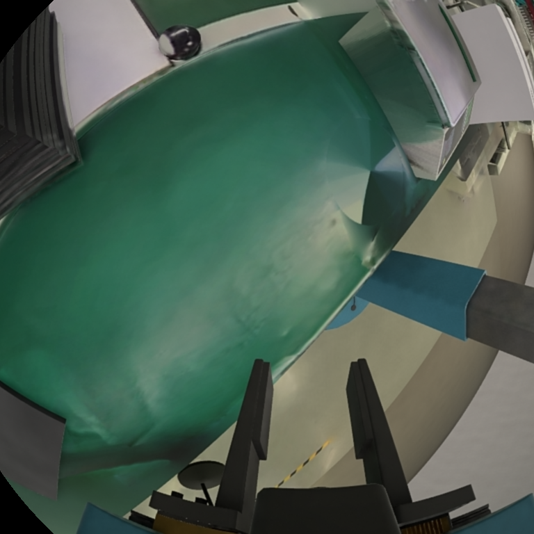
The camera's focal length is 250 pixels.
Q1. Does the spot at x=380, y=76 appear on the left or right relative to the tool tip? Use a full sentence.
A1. To grasp the spot at x=380, y=76, the jaws have to slide right.

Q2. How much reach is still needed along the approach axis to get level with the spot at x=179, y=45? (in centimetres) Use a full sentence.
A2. The spot at x=179, y=45 lies ahead of the gripper tips, along the gripper axis, by 17.2 cm.

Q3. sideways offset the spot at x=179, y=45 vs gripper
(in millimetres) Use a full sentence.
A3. I need to move sideways to line up with the spot at x=179, y=45, and the move is 134 mm to the left.

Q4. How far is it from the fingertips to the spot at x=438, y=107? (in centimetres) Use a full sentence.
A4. The straight-line distance between the gripper tips and the spot at x=438, y=107 is 36.8 cm.

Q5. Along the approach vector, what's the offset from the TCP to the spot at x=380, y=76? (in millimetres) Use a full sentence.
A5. The axial distance from the jaws to the spot at x=380, y=76 is 305 mm.

